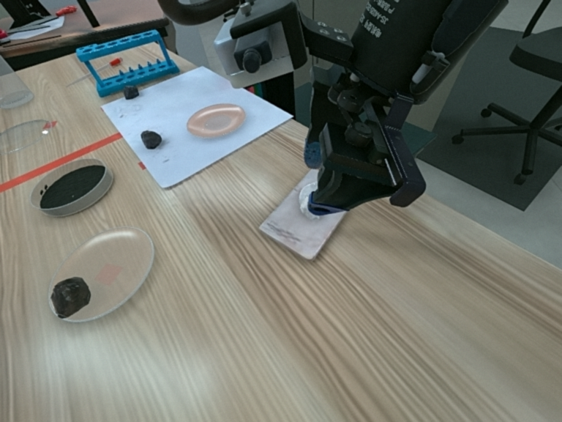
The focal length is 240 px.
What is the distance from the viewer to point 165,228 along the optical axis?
0.821ft

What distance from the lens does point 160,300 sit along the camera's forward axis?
0.204 metres

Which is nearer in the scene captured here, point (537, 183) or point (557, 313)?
point (557, 313)

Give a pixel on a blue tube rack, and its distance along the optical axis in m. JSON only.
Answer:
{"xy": [159, 69], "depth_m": 0.490}

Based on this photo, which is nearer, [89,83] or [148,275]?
[148,275]

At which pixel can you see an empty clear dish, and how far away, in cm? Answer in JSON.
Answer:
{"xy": [23, 133], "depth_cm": 39.2}

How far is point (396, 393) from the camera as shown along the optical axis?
0.151 m

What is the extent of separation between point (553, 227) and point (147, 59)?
1.610 m

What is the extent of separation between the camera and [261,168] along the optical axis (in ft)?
0.965

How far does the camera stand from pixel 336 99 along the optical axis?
5.45 inches

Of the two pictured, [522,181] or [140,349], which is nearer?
[140,349]

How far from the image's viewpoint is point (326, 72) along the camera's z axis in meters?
0.192

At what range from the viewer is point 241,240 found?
232 millimetres

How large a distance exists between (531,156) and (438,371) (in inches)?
59.18

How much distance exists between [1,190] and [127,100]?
235mm

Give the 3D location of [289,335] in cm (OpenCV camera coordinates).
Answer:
(0.6, 9.3, 17.7)

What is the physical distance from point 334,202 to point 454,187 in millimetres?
1314

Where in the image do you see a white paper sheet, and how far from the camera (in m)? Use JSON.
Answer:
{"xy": [133, 116], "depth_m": 0.400}

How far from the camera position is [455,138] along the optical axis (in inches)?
52.84

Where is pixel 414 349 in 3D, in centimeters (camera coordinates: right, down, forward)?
(9.3, 9.7, 16.4)
